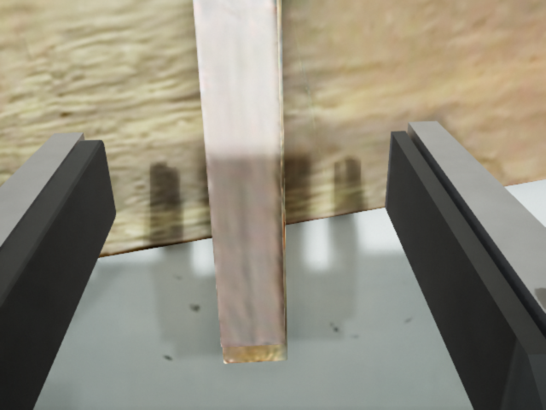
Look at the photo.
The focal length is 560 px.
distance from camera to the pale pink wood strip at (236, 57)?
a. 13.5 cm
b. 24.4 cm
a
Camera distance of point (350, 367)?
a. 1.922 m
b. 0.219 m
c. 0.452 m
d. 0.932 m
b
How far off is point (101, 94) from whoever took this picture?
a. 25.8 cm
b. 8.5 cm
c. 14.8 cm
c
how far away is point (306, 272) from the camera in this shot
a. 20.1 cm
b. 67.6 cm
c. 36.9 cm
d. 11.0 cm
a
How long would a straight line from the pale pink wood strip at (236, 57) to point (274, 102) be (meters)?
0.014 m
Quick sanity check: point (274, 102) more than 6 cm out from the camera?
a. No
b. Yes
b
